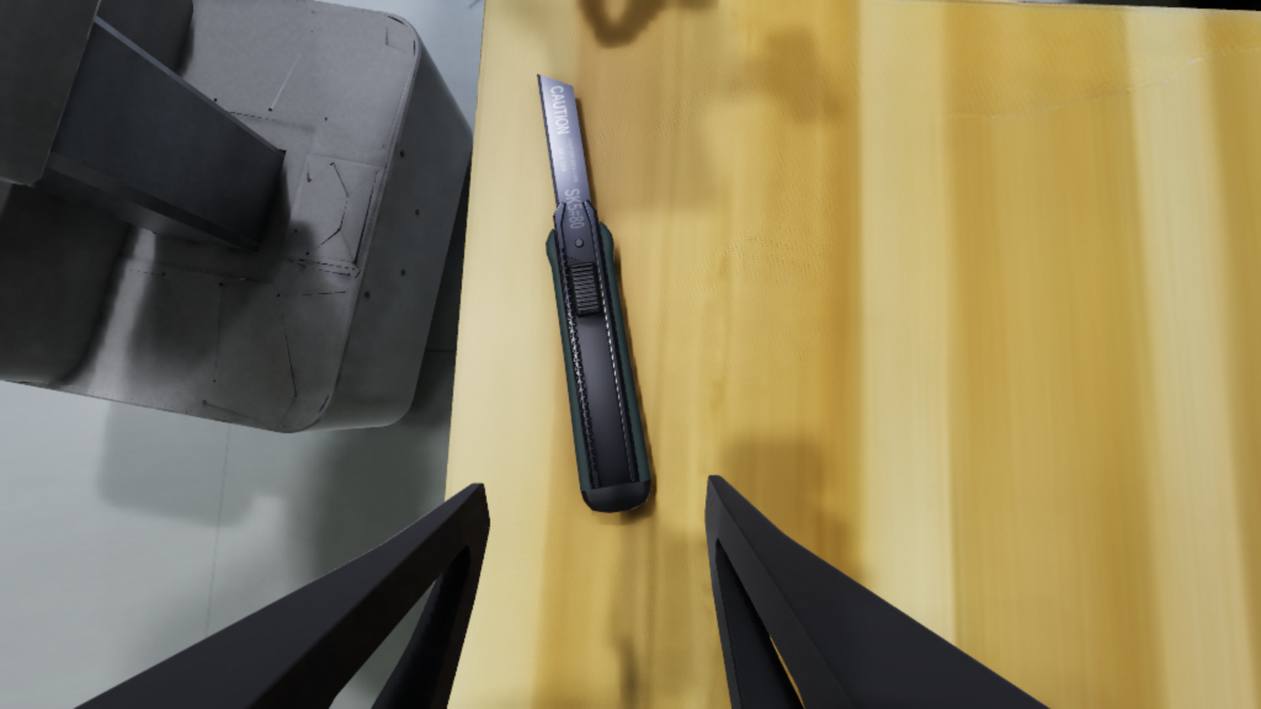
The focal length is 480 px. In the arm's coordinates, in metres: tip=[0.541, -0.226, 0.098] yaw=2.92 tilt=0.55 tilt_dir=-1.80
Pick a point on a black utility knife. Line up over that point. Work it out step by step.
Black utility knife: at (623, 462)
Where the gripper would land: (612, 455)
Offset right in the picture ≈ 0.006 m
Offset up in the picture ≈ -0.003 m
Picture right, in the arm's axes = (cos(yaw), sin(yaw)) = (cos(2.92), sin(2.92)) = (-0.976, 0.220)
Picture up, in the arm's axes = (-sin(yaw), cos(yaw)) = (-0.220, -0.976)
Move = offset right * picture right + offset up * picture up = 0.006 * (-0.976, 0.220) + (-0.003) * (-0.220, -0.976) = (-0.005, 0.004) m
New position = tip + move = (0.541, -0.226) + (-0.005, 0.004) = (0.536, -0.222) m
Length of the move = sqrt((-0.005)^2 + 0.004^2) = 0.006 m
Lined up before the move (within 0.02 m)? 0.006 < 0.02, so yes
